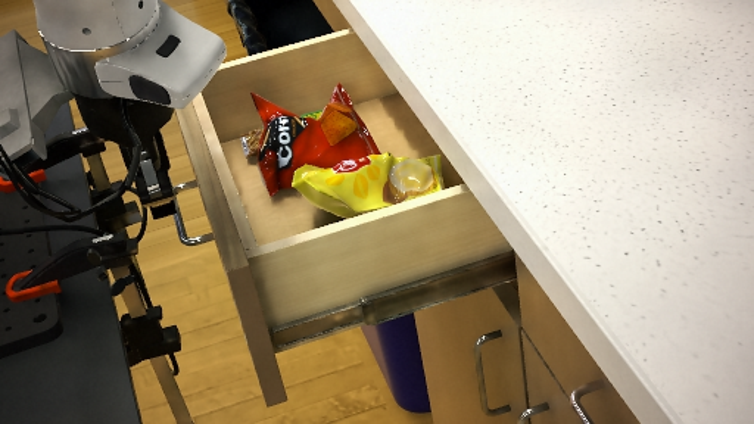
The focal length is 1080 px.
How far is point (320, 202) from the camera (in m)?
1.016
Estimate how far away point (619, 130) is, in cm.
83.7
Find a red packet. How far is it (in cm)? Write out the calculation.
Position in the image: (326, 143)
Opposite edges: (259, 145), (353, 108)
Apparent size = √((353 − 259)² + (145 − 108)²) = 101 px
Physical size ≈ 11.1 cm
Distance from the camera = focal length × physical size / apparent size = 1080 × 11.1 / 101 = 118.7 cm
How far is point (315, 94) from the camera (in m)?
1.226
